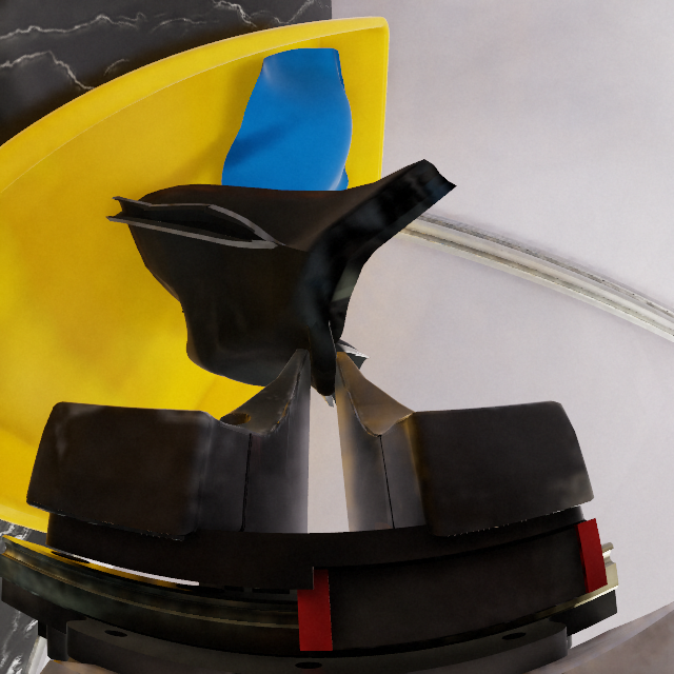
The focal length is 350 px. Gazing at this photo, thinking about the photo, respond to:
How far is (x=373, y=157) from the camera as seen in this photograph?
31.3cm

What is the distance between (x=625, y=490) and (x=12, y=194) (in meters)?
0.48

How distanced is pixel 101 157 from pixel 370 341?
0.28m

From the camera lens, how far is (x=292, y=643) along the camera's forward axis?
2.5 centimetres

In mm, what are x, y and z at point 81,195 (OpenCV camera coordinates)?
(-114, -63, 118)

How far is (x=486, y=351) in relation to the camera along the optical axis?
335 millimetres

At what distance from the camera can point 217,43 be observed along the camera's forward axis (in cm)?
8.9

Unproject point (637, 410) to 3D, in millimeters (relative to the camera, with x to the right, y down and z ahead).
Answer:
(336, 82, 284)

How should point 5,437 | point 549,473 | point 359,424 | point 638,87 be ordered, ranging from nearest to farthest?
point 549,473, point 359,424, point 5,437, point 638,87

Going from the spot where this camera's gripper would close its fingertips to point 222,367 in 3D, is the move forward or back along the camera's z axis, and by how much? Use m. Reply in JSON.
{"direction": "forward", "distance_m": 0.028}

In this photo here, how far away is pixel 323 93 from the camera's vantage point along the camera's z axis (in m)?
0.22

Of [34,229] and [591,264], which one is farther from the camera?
[591,264]

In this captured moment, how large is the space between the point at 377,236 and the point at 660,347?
1.559 feet

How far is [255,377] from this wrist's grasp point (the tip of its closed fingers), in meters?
0.06

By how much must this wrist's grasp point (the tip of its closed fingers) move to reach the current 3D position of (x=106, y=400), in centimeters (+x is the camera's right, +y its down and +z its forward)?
(-12.7, 3.3, 2.9)

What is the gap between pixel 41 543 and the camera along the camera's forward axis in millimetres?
130

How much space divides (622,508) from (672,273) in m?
0.29

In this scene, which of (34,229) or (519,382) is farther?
(519,382)

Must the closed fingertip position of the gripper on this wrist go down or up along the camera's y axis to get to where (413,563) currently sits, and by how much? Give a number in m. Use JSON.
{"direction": "down", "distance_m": 0.016}

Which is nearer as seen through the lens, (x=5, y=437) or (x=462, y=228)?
(x=5, y=437)

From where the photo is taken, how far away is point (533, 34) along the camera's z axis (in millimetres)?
191

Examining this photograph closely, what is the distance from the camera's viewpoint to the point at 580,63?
190 mm

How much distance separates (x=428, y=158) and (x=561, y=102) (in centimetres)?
16.6

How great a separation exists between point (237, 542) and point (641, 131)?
411 millimetres

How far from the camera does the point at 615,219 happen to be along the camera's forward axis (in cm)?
29.1

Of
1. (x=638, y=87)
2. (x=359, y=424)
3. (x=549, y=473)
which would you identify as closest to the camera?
(x=549, y=473)

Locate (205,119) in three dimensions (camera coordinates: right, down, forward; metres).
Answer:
(-0.078, -0.129, 0.169)
